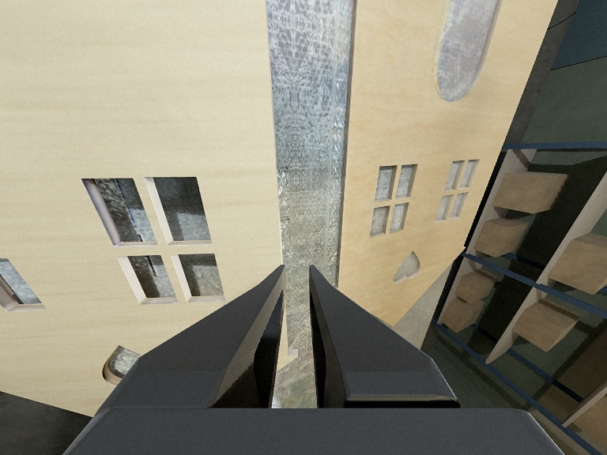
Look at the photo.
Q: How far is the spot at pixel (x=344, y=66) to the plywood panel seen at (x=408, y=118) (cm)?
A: 19.4 cm
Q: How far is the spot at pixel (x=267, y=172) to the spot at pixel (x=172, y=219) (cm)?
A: 23.4 cm
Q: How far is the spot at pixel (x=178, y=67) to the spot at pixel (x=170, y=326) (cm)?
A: 37.7 cm
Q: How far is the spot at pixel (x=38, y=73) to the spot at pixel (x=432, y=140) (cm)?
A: 68.2 cm
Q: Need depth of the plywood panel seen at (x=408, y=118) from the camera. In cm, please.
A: 42.2 cm
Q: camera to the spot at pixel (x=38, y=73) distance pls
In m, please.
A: 0.172 m
